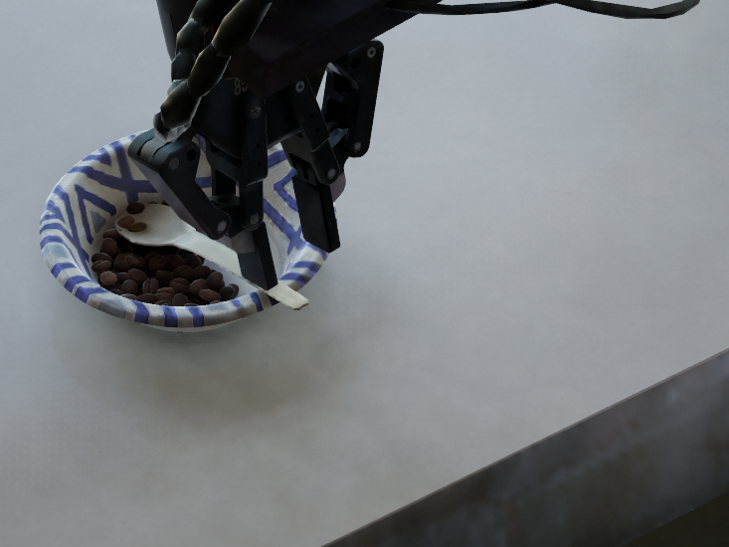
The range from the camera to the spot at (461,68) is 148 cm.
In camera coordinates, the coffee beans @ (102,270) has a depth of 134 cm.
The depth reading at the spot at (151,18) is 152 cm.
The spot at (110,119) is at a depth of 145 cm.
